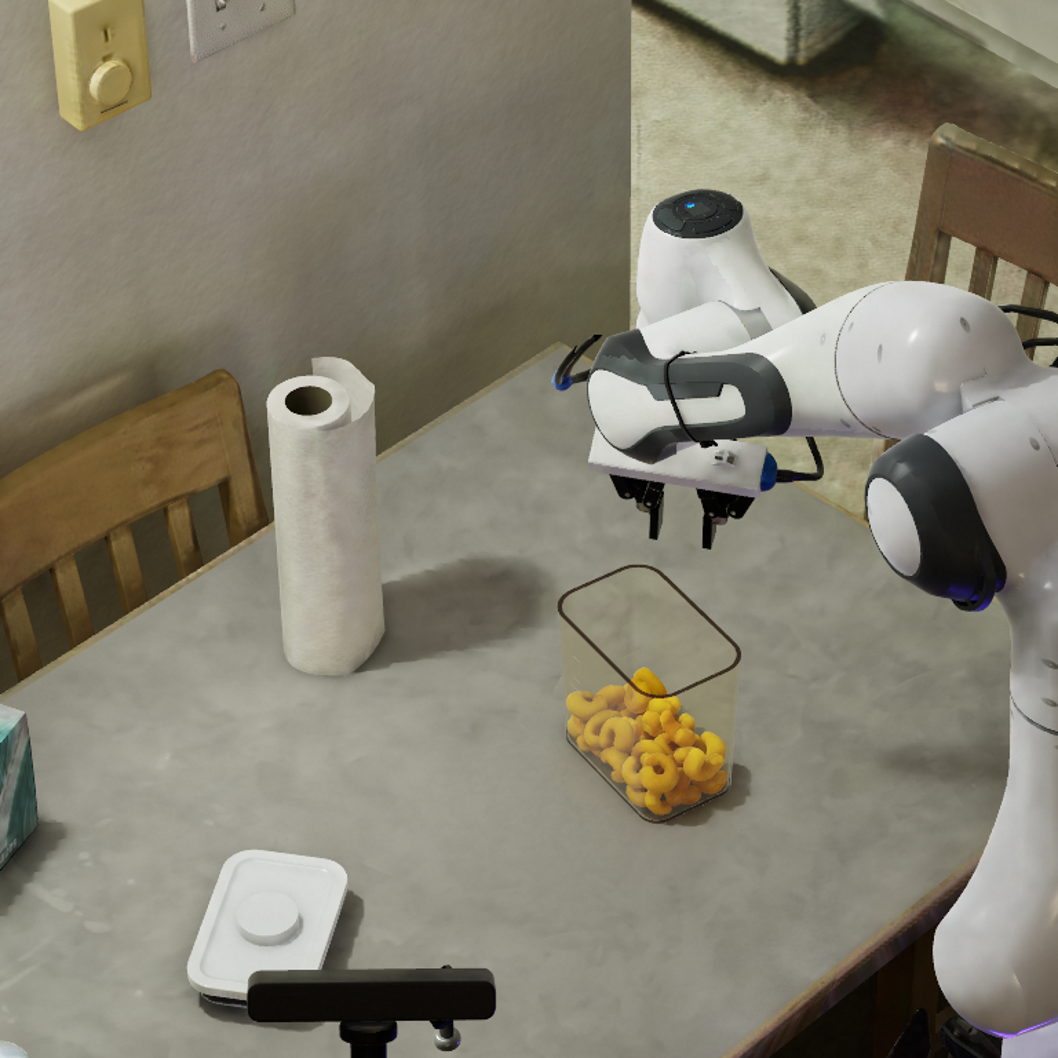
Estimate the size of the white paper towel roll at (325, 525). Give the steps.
Actual span ≈ 29.0 cm
Edge pixels: (318, 358), (333, 674)
Span in pixels = √((333 − 318)² + (674 − 358)²) = 316 px
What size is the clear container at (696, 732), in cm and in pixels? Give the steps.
Actual span ≈ 22.1 cm
Edge pixels: (645, 565), (660, 823)
Span in pixels = √((660 − 645)² + (823 − 565)²) = 258 px
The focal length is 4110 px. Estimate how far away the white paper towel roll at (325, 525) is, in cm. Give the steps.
Distance from the camera = focal length × actual span ÷ span in pixels = 4110 × 29.0 ÷ 316 = 377.2 cm
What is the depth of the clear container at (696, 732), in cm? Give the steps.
Distance from the camera = focal length × actual span ÷ span in pixels = 4110 × 22.1 ÷ 258 = 352.1 cm
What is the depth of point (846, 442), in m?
5.059
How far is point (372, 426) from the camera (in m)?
3.494
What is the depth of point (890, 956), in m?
3.393
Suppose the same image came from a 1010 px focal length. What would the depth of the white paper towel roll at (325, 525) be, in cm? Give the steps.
Distance from the camera = focal length × actual span ÷ span in pixels = 1010 × 29.0 ÷ 316 = 92.7 cm
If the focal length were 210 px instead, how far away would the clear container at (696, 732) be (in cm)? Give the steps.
Distance from the camera = focal length × actual span ÷ span in pixels = 210 × 22.1 ÷ 258 = 18.0 cm
